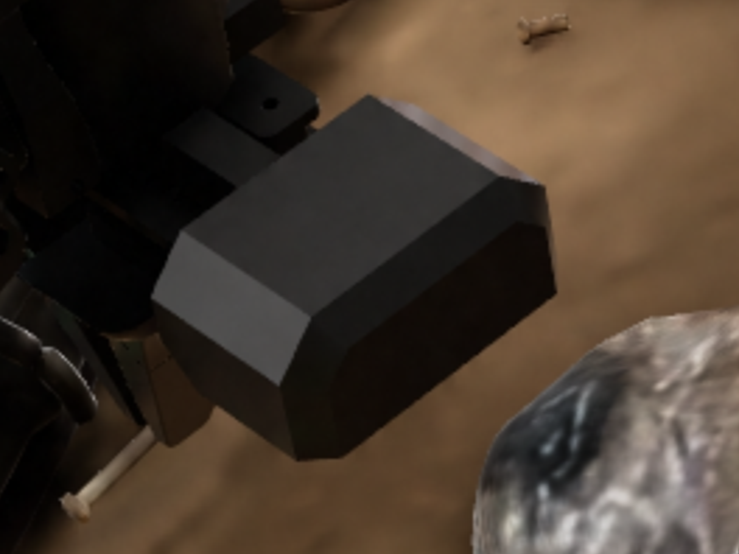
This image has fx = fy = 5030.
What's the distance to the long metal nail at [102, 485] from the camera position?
955mm
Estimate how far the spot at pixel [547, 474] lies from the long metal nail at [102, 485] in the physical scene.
89mm
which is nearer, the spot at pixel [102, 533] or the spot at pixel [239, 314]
the spot at pixel [239, 314]
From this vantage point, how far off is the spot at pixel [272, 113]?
889mm
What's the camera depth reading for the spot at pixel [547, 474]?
926mm
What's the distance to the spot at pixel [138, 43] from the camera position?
864mm
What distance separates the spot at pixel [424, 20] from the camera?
1041mm
